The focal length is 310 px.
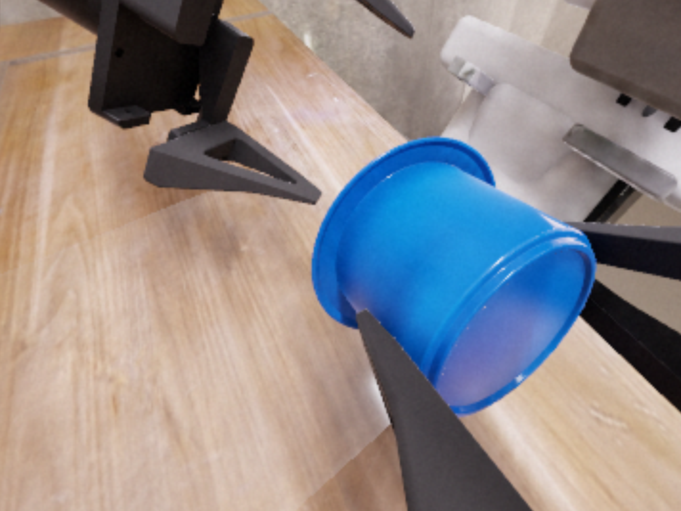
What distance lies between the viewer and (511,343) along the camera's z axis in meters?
0.078

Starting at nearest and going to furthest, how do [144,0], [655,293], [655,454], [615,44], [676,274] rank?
[676,274], [144,0], [655,454], [615,44], [655,293]

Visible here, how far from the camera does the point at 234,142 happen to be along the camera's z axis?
0.593 ft

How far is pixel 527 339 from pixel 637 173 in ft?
1.345

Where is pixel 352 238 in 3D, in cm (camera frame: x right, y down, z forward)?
(0.5, -0.6, 8.9)

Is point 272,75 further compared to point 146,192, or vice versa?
point 272,75

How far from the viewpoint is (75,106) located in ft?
1.533

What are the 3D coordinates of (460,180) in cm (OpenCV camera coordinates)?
(3.4, -2.2, 8.1)

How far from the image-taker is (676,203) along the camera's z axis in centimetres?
35.2

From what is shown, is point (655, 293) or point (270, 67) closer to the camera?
point (270, 67)

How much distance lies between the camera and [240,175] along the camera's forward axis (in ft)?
0.495

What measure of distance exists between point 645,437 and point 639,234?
0.706 feet

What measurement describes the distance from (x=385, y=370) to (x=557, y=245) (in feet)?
0.142

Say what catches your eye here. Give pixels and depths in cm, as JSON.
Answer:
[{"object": "blue container", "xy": [483, 320], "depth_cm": 6.5}]

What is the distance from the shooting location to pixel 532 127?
1.488 ft

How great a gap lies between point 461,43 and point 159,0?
0.632 meters

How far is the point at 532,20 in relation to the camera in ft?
3.760

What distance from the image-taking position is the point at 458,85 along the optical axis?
126.7cm
